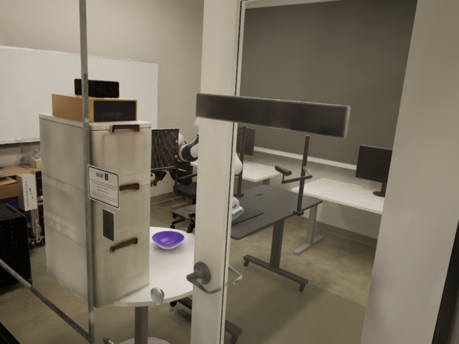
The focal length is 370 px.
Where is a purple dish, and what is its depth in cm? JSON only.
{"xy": [163, 239], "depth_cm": 237.3}
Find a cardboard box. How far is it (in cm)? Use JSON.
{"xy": [115, 113], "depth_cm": 163.0}
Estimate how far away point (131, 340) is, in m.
2.523
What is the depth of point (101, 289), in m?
1.642
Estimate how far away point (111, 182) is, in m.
1.396
